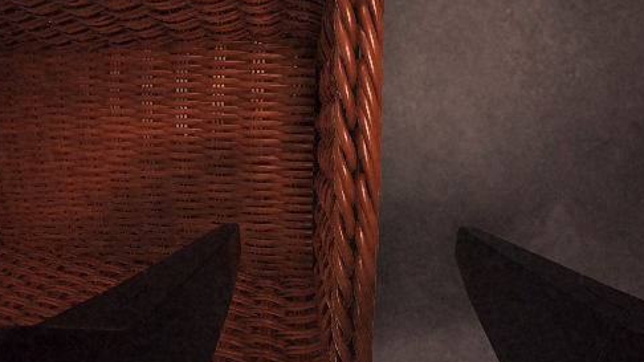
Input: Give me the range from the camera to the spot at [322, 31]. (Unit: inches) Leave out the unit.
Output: 5.9
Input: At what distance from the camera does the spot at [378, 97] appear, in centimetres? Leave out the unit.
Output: 11.4
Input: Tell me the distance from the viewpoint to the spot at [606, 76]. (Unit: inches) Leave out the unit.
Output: 5.9
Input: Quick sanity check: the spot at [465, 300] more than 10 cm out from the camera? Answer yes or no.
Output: yes
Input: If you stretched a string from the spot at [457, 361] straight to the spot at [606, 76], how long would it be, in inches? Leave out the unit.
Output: 5.8
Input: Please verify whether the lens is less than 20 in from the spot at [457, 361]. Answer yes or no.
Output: yes
